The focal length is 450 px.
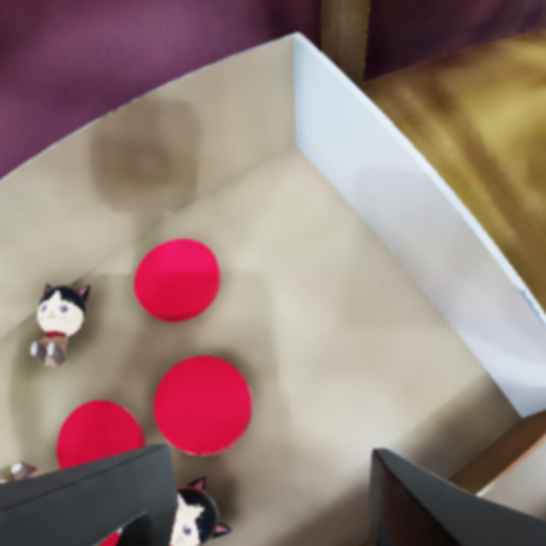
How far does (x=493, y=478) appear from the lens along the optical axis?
12.8cm

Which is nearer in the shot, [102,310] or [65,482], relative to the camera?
[65,482]

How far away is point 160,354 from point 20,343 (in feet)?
0.286

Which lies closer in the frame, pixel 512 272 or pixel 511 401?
pixel 512 272

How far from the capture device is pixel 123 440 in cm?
18.5

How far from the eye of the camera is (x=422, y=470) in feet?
0.178

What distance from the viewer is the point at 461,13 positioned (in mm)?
359

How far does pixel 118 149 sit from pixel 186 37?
0.364 feet

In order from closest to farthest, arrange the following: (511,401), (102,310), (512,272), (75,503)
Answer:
(75,503) < (512,272) < (511,401) < (102,310)

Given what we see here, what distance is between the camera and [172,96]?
193 millimetres

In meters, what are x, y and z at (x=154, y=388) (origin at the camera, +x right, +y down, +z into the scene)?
(-0.057, 0.053, 0.203)

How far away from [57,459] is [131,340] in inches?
2.79

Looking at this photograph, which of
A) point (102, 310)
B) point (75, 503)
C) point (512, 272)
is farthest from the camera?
point (102, 310)

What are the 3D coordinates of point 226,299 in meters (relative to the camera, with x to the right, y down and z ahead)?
(-0.023, 0.013, 0.223)

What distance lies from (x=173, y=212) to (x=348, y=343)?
123mm

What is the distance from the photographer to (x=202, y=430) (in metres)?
0.184

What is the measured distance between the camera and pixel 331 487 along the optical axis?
0.175 metres

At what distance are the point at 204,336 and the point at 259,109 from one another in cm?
12.2

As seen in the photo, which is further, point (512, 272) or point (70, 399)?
point (70, 399)

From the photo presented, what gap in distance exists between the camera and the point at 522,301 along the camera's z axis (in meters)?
0.153

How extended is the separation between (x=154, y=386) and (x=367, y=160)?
0.484 ft

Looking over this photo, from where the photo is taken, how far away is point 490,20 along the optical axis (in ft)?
1.247

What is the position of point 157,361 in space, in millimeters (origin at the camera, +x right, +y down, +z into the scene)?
(-56, 41, 210)
